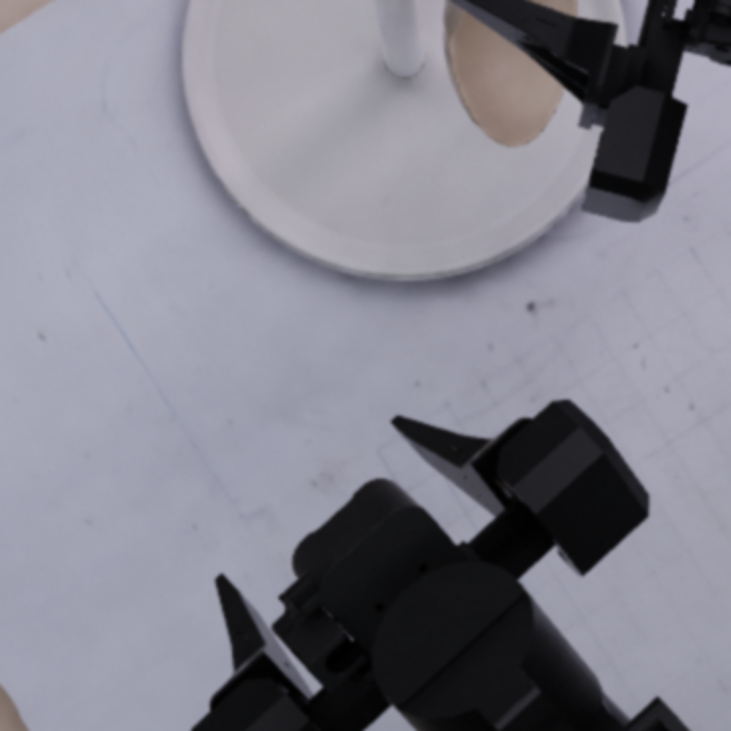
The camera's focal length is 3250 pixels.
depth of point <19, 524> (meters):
1.53
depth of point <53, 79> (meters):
1.55
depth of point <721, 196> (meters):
1.54
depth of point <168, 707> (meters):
1.52
